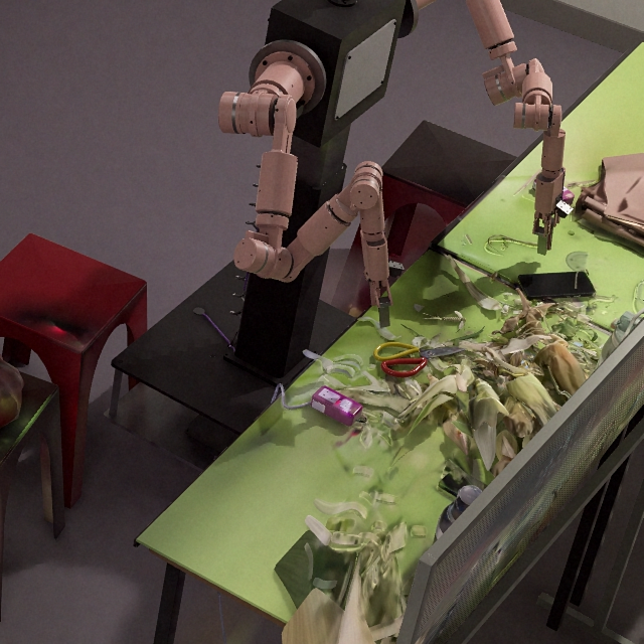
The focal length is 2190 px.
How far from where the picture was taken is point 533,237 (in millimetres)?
5075

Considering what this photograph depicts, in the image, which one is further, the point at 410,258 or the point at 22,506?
the point at 410,258

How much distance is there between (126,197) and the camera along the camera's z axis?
20.856ft

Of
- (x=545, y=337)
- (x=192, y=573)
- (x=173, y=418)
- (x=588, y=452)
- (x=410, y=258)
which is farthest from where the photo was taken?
(x=410, y=258)

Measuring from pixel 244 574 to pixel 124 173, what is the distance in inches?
101.20

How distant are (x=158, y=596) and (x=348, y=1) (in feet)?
4.815

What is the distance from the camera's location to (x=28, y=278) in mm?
5263

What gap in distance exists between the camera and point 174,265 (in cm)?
614.6

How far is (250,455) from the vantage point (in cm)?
434.1

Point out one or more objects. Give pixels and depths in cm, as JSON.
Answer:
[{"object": "husk shred", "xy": [350, 631], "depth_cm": 397.4}]

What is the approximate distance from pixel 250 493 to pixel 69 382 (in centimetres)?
101.4

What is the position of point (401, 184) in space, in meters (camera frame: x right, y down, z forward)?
(0.211, -0.362, 5.785)

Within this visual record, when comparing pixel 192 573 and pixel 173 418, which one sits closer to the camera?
pixel 192 573

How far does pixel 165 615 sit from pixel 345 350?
744 millimetres

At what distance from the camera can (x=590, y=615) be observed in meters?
5.333

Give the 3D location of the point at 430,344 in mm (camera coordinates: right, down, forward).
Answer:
(232, 49, 4703)

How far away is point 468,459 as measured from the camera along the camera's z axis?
4.438 metres

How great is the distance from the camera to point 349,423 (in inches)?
175.04
